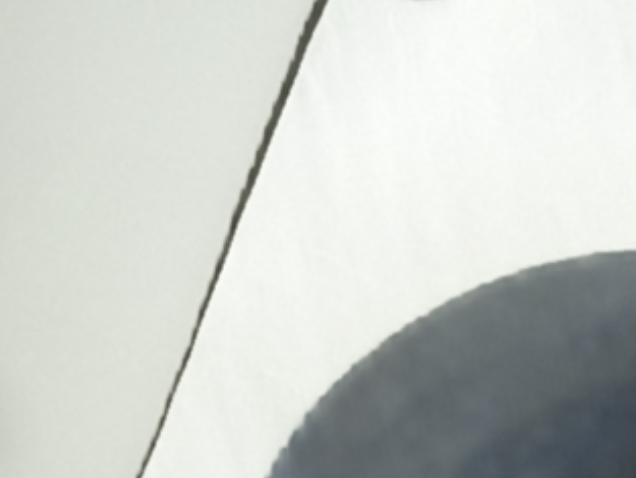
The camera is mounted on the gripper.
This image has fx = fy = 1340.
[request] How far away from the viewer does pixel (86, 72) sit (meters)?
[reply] 0.216 m
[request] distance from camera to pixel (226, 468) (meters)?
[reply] 0.224 m
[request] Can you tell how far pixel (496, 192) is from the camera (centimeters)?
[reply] 20.9 cm
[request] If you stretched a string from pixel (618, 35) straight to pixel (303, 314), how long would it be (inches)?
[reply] 2.6 in
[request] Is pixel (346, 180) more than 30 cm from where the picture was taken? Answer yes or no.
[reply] No
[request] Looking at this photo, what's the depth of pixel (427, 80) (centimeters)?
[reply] 20.7 cm
